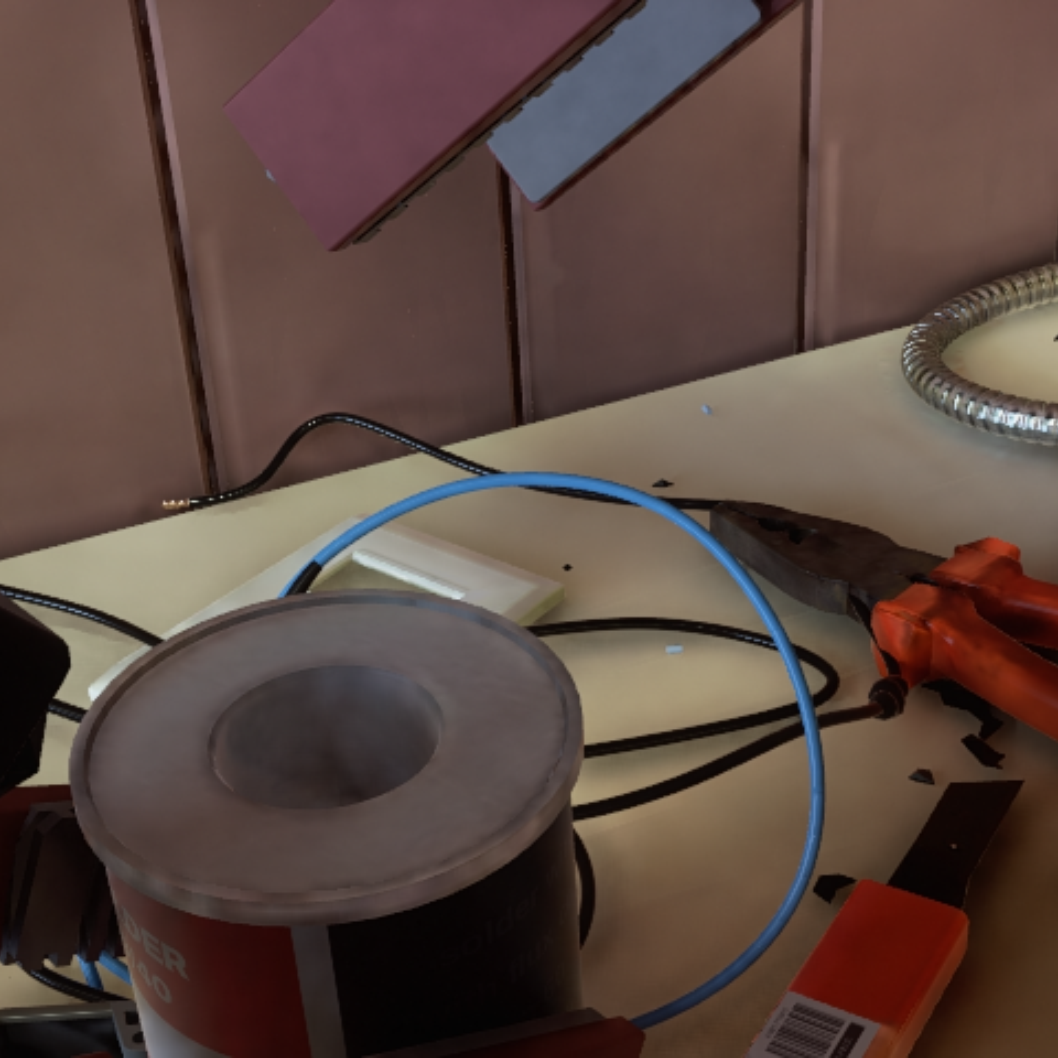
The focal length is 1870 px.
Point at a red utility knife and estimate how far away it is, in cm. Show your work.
Position in the image: (873, 997)
Opposite edges: (848, 895), (956, 967)
Apparent size = sqrt((956 - 848)**2 + (967 - 895)**2) = 130 px
Actual size ~ 2.7 cm
Distance = focal length * actual size / apparent size = 1870 * 2.7 / 130 = 38.8 cm
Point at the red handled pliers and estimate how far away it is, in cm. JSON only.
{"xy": [964, 620], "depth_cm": 50.0}
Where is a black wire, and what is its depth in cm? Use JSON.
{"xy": [772, 646], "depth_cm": 52.8}
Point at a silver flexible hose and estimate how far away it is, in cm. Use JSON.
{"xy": [1037, 422], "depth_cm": 60.7}
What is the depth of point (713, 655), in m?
0.529
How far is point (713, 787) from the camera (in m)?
0.478
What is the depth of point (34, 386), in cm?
58.9
